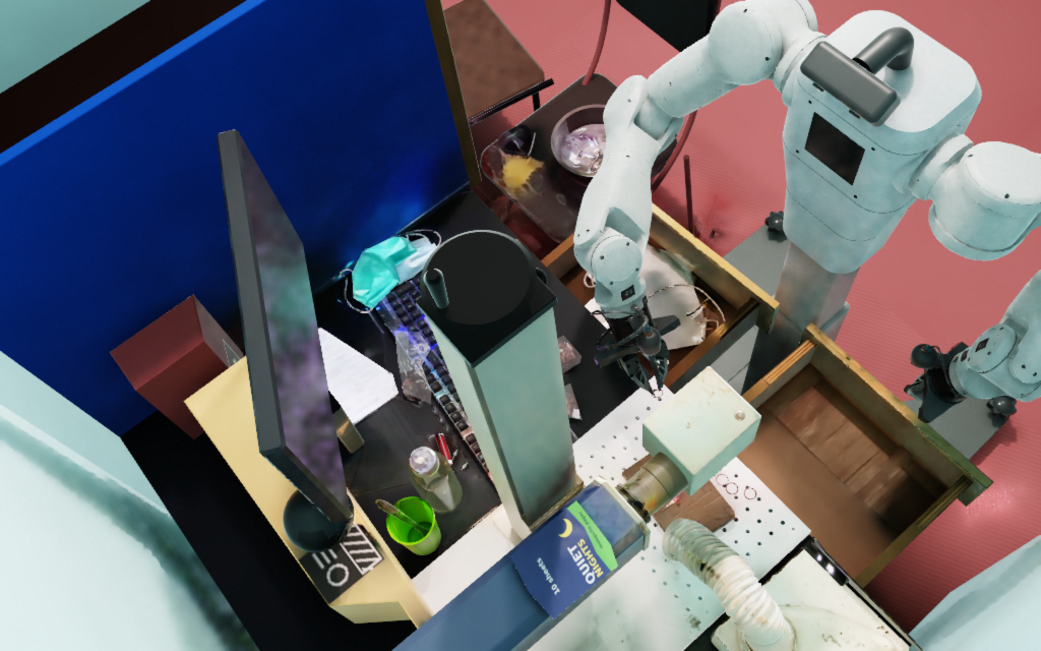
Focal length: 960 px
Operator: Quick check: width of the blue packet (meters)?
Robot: 0.11
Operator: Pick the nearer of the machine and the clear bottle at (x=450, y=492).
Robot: machine
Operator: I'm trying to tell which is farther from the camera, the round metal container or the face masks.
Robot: round metal container
